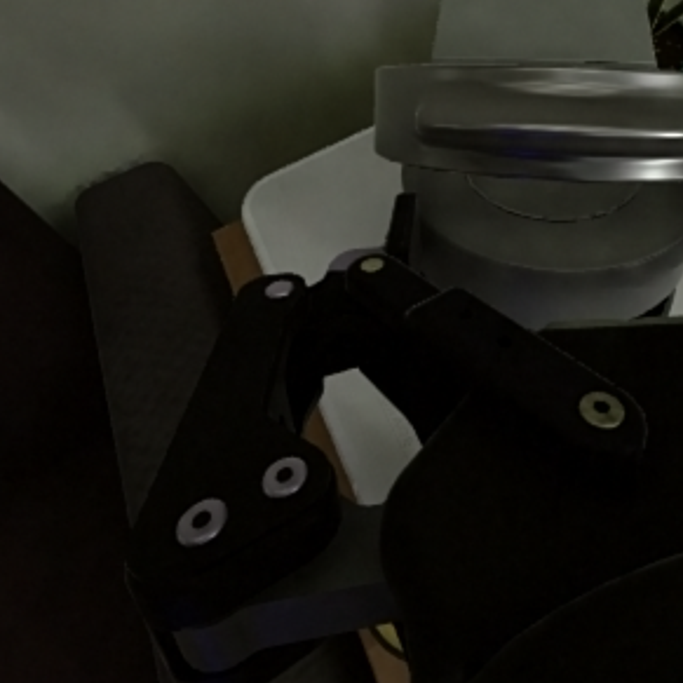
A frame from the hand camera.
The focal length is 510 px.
From the lens, the point at x=538, y=144 is about 93mm away.
The estimated depth of the point at x=34, y=618 from the camera is 778mm.
The plant located at x=670, y=57 appears at a camera distance of 397mm.
Straight-line distance, the point at x=538, y=144 to the plant located at x=670, y=57: 487mm.
From where the picture was taken, the point at x=92, y=630 is about 757mm away.
